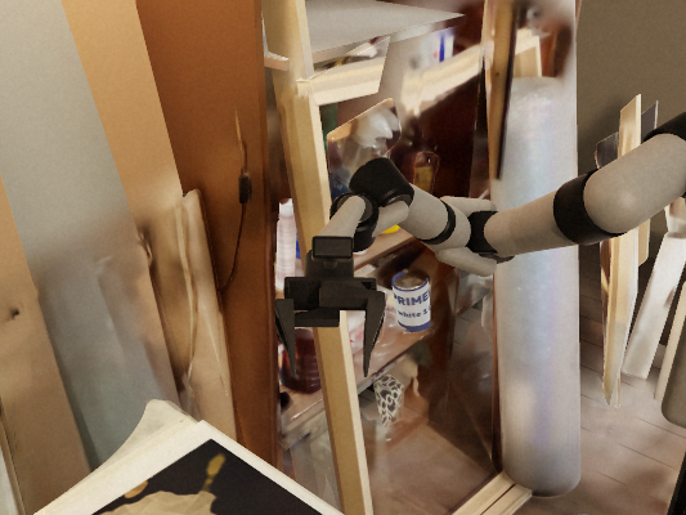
Input: Determine whether the white roll at pixel (550, 292) is positioned at a distance of less than 3.2 metres from the camera. True or false?
Output: True
Input: In this picture, how far from the camera is the spot at (555, 285)? A rough figure will do. Reply in plain English.
Output: Maybe 1.7 metres.
Input: I'm trying to figure out if the spot at (66, 504) or the spot at (673, 412) is closer to the camera. Which? Reply in plain English.
Output: The spot at (66, 504), by the look of it.
Input: i need the depth for the spot at (224, 412)
A rough figure will do. Reply in plain English.
Output: Approximately 1.6 metres.
Input: Which sits further from the lens, the spot at (556, 5) or the spot at (519, 249)? Reply in plain English.
Output: The spot at (556, 5) is the farther one.
Input: i need the depth for the spot at (684, 339)
A rough figure will do. Reply in plain English.
Output: Approximately 1.0 metres.
